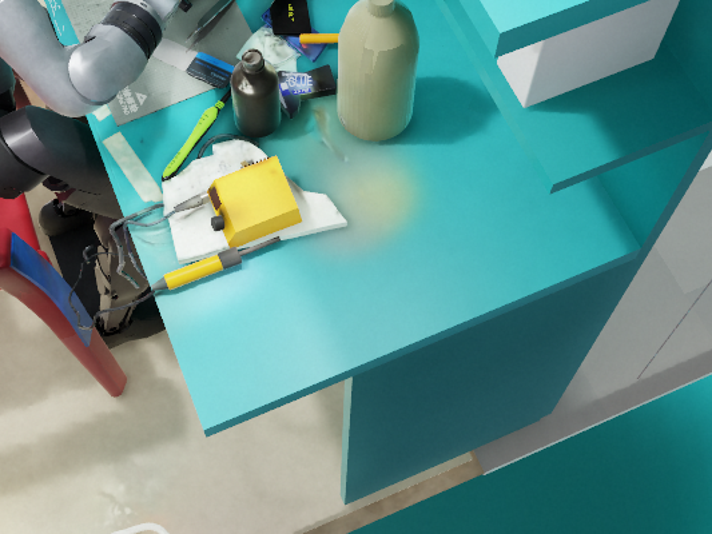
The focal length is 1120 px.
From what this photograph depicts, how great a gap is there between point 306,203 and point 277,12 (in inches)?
11.21

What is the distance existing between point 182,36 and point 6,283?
39.9 centimetres

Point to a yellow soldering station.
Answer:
[235,202]

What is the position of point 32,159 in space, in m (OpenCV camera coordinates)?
(-0.411, -0.137, 1.414)

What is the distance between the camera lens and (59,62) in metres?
1.115

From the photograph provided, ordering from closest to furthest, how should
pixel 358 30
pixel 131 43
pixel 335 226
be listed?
1. pixel 131 43
2. pixel 358 30
3. pixel 335 226

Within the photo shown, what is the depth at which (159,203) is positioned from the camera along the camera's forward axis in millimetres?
1360

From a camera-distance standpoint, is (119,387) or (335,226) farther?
(119,387)

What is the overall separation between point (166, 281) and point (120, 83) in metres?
0.254

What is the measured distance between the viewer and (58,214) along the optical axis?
2072mm

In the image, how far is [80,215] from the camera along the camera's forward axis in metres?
2.077

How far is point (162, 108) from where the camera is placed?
4.661 ft

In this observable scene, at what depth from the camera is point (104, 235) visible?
1.703 meters

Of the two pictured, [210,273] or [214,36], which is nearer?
[210,273]

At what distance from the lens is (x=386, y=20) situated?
1.227 m

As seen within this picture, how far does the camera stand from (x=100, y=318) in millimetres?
1978

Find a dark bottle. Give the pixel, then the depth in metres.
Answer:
(245,87), 1.316 metres

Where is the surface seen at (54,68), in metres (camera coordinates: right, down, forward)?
(-0.301, -0.198, 1.111)

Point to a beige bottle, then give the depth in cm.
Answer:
[370,106], 133.0 cm

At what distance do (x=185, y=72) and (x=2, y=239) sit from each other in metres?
0.317
